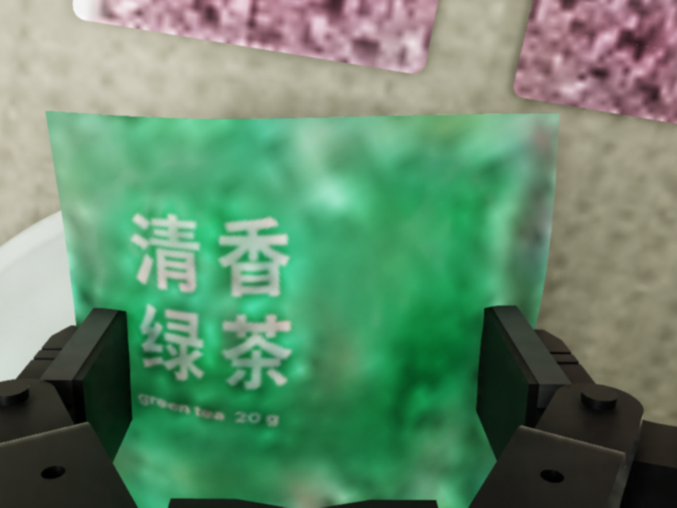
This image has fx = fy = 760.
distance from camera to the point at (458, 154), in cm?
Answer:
14.0 cm
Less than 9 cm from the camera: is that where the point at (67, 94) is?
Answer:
No
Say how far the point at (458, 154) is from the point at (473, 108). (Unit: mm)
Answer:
55 mm
